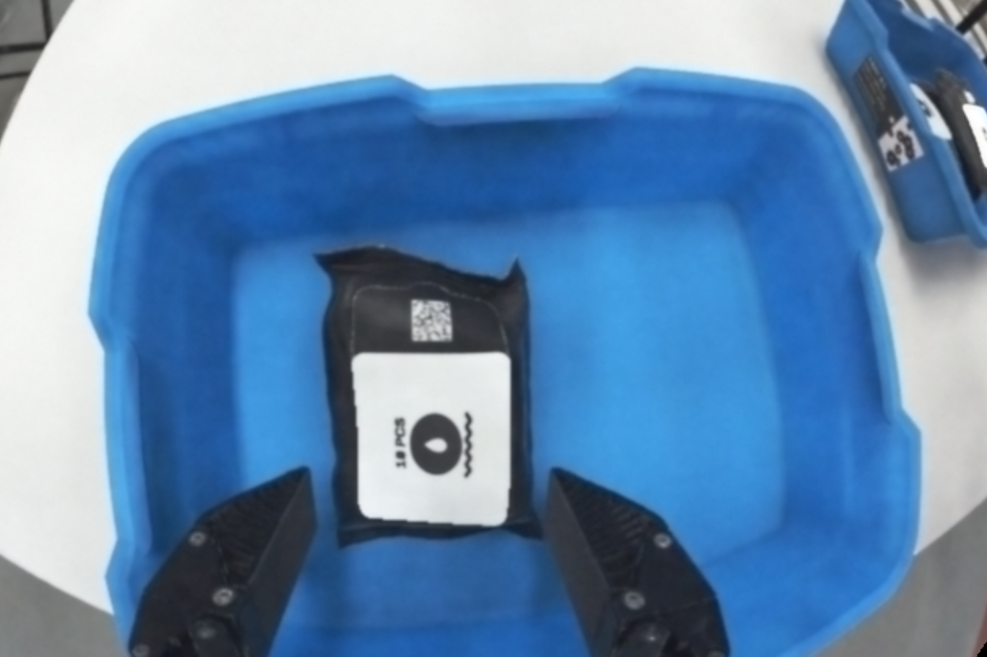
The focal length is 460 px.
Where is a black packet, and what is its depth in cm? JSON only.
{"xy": [401, 466], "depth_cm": 15.5}
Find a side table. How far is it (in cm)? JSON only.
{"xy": [20, 47], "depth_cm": 60.8}
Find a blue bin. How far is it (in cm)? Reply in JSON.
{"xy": [879, 88], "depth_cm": 20.8}
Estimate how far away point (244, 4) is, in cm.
26.4
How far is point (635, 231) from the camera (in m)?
0.213
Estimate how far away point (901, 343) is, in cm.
19.6
